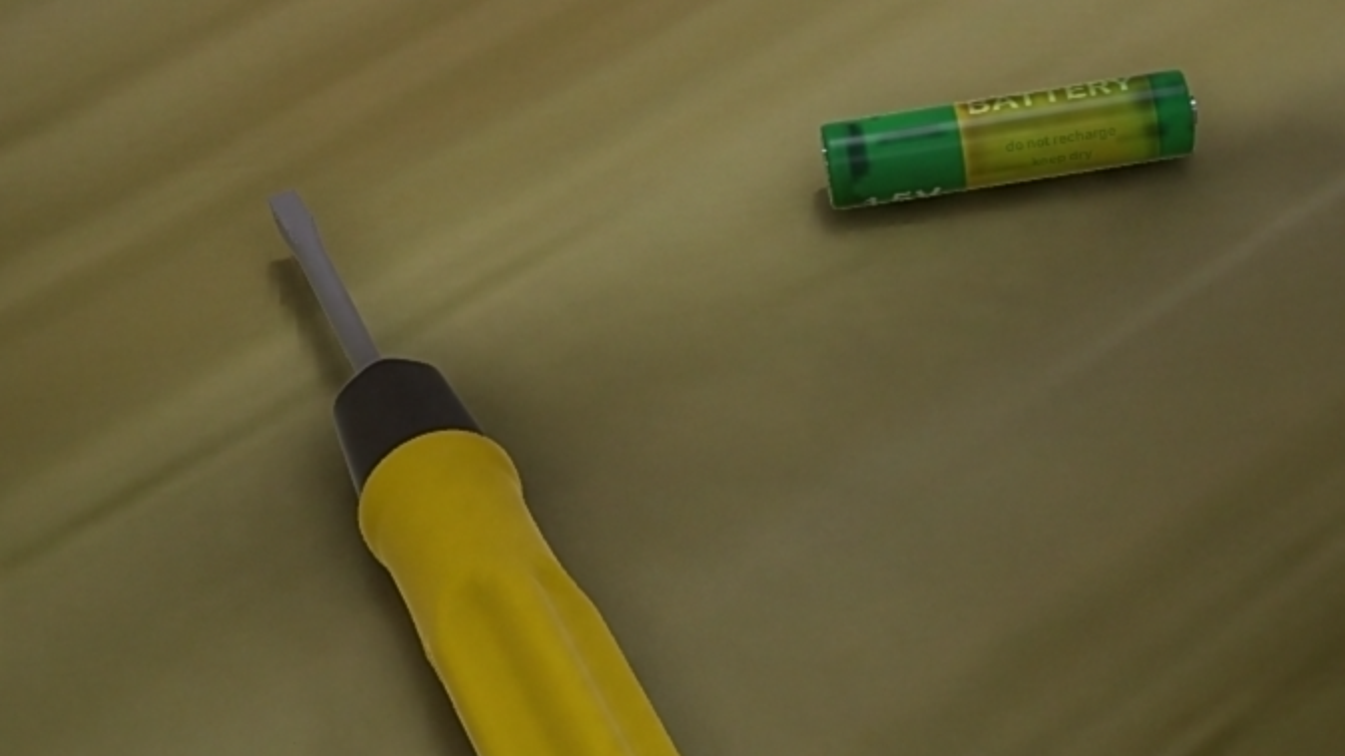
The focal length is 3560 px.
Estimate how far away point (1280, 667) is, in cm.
35.0
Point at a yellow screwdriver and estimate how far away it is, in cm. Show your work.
Location: (444, 539)
Endpoints: (387, 568), (522, 493)
Size in the image = sqrt((522 - 387)^2 + (568 - 493)^2) = 154 px
Real size ≈ 1.6 cm
Distance = focal length * real size / size in the image = 3560 * 1.6 / 154 = 37.0 cm
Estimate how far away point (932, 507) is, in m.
0.377
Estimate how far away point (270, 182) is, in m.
0.443
